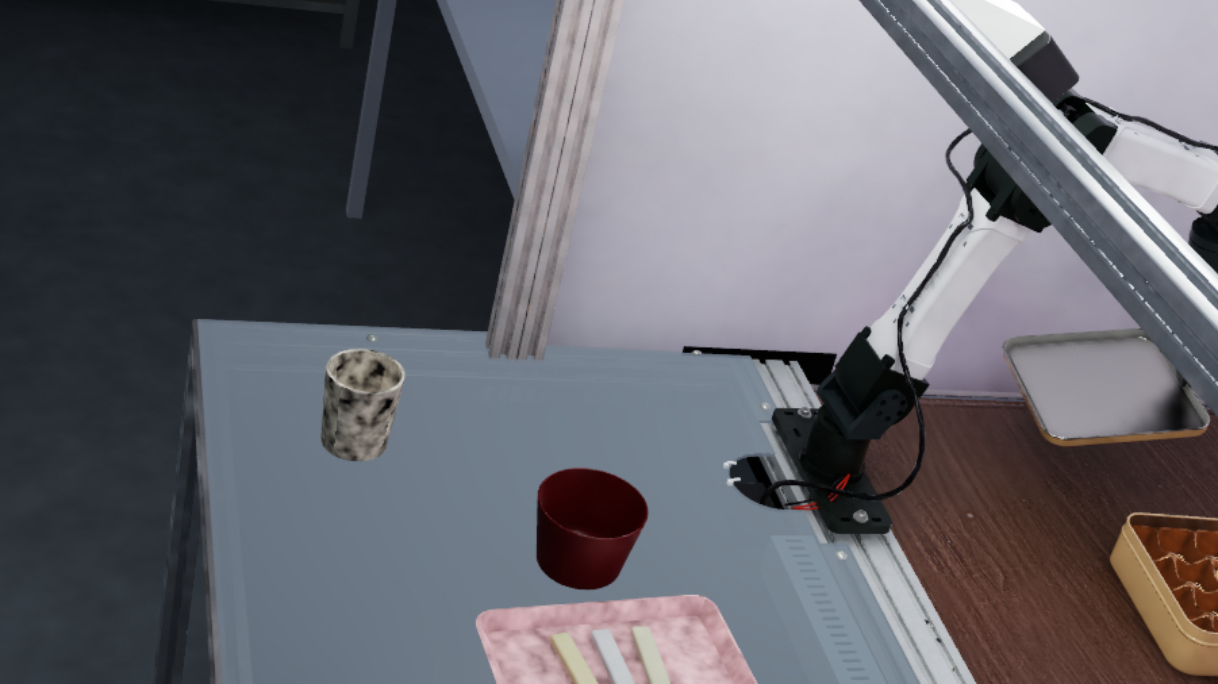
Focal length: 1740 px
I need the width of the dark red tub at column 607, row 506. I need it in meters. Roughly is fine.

0.1 m

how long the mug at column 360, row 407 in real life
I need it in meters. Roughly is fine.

0.1 m

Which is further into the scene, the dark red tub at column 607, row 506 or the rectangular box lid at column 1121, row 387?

The rectangular box lid

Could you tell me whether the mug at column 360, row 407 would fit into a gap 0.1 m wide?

Yes

